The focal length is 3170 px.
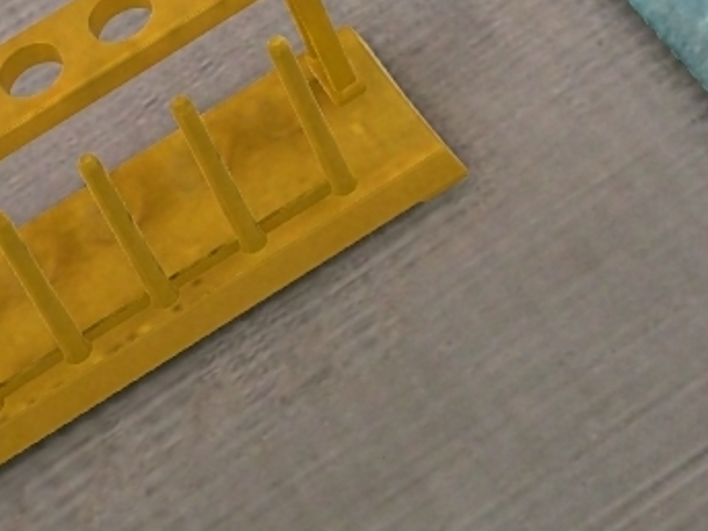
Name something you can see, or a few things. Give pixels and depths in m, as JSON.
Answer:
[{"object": "yellow test tube rack", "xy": [116, 248], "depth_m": 0.997}]

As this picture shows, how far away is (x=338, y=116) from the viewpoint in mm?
1004

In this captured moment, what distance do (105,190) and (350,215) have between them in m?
0.09

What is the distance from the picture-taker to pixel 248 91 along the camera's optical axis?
1.02m

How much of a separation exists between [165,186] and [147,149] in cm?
2.0

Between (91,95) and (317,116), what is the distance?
0.07m

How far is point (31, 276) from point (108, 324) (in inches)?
1.57

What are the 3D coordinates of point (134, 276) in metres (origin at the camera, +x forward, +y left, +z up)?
(0.988, 0.068, -0.004)

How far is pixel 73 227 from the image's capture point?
100.9cm

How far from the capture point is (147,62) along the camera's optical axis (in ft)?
3.12

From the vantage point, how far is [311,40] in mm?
987

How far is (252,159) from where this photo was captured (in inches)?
39.50

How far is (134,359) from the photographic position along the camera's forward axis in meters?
0.97

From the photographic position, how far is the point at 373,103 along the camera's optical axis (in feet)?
3.29

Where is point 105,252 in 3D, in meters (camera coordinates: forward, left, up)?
(0.998, 0.078, 0.004)
